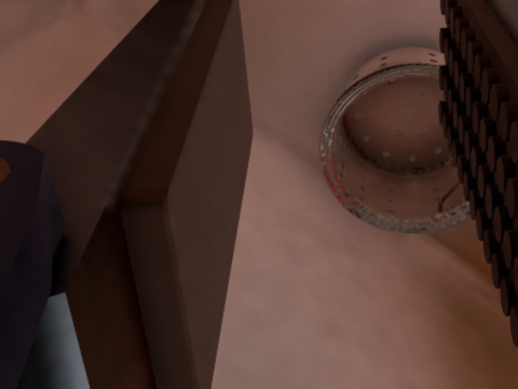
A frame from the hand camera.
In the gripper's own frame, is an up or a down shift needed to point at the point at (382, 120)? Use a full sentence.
In the gripper's frame, pointing straight at the point at (382, 120) requires the gripper to move down.
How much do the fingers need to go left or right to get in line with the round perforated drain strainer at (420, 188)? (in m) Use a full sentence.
The side-to-side move that centers the gripper on the round perforated drain strainer at (420, 188) is 0.045 m right.
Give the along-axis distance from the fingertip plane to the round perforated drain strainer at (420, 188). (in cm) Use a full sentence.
Projected onto the approach axis, the distance from the fingertips to the round perforated drain strainer at (420, 188) comes to 22.9 cm.
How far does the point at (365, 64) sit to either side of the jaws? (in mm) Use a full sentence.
The TCP must translate sideways to align with the point at (365, 64), by 18 mm right.
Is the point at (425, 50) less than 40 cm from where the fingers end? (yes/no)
Yes
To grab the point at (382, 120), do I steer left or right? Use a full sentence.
To bring the tool in line with the point at (382, 120), nudge it right.
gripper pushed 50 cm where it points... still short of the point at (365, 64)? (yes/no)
No
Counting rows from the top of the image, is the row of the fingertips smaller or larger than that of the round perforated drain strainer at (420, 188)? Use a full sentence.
The row number is smaller for the fingertips.
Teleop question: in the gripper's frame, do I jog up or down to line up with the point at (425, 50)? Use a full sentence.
In gripper coordinates, pointing straight at the point at (425, 50) requires the gripper to move down.
